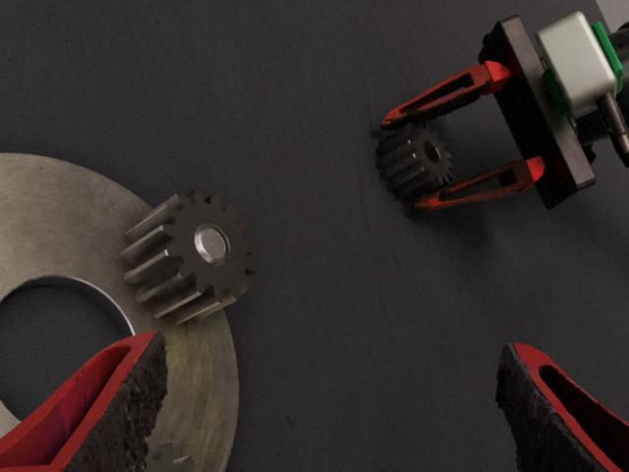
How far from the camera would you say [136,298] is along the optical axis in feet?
0.810

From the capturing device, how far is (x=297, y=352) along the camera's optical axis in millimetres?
309

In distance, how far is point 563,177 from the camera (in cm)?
40.0

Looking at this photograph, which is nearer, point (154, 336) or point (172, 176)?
point (154, 336)

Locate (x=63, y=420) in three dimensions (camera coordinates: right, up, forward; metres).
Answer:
(-0.038, -0.028, 0.110)

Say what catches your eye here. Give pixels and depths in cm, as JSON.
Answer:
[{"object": "silver planetary gear", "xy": [428, 164], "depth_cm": 40.6}]

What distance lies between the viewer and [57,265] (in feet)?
0.759

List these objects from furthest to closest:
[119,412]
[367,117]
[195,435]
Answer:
[367,117], [195,435], [119,412]

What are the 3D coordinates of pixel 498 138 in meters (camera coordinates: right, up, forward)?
(0.147, 0.078, 0.574)

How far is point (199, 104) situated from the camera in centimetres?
32.5

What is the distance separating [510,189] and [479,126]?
0.518ft

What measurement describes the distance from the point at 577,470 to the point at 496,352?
351 millimetres

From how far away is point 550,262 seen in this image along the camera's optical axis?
0.554 m

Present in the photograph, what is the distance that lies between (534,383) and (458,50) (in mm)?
501

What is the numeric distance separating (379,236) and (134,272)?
177 millimetres

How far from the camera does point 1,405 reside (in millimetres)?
201

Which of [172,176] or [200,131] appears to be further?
[200,131]

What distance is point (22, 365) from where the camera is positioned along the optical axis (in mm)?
218
